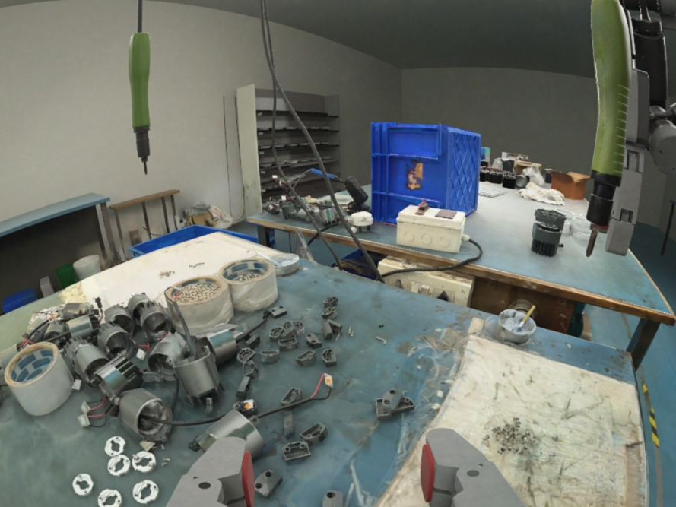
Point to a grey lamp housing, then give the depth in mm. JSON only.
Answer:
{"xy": [236, 428], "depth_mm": 207}

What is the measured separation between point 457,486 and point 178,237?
175.8 cm

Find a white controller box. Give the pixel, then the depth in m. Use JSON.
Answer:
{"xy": [432, 234], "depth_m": 0.696}

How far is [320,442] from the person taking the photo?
240 mm

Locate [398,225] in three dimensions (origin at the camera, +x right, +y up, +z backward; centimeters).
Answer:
(14.6, 6.8, -73.1)

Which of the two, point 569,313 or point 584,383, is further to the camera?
point 569,313

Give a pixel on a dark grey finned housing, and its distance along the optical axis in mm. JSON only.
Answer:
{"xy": [544, 232], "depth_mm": 644}

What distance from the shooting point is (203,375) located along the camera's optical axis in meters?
0.266

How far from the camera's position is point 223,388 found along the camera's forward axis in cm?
28.3

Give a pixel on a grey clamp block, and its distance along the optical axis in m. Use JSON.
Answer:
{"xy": [328, 506], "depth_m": 0.174}

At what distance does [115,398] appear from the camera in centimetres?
23.7

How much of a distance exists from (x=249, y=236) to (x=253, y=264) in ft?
3.125

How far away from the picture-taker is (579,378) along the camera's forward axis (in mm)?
269

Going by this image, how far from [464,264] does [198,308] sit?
1.744 ft

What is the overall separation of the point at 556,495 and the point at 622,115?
0.349 meters

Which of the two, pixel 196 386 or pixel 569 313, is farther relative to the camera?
pixel 569 313

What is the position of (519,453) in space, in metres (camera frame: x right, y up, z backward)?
(0.170, -0.183, -0.204)

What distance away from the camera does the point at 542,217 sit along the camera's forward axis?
636 mm

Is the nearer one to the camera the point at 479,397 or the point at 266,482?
the point at 266,482

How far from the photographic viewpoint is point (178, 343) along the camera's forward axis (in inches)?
12.53

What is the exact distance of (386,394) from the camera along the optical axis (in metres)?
0.275
